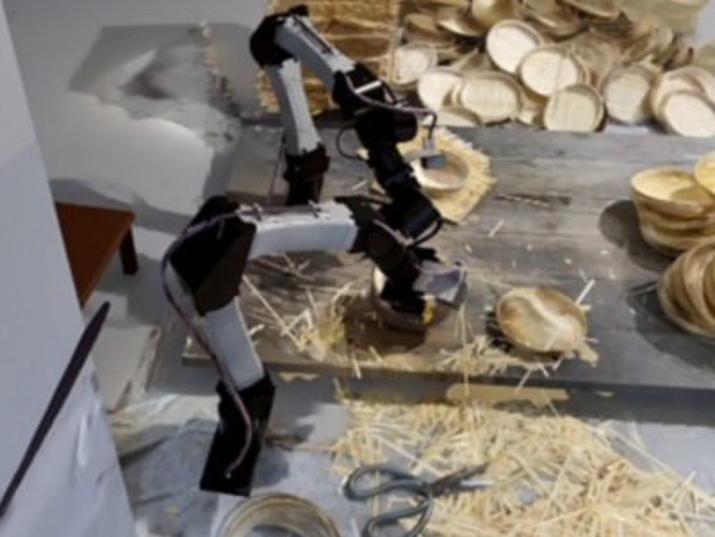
<question>what depth is the grey metal shears seen at (455, 484) at
No need to be exact.</question>
<answer>Approx. 1.3 metres.</answer>
<question>what depth is the point at (427, 104) at
No need to be exact.</question>
<answer>Approx. 2.2 metres.</answer>
<question>what depth is the point at (252, 514) at
No need to be exact.</question>
<answer>Approx. 1.3 metres.</answer>
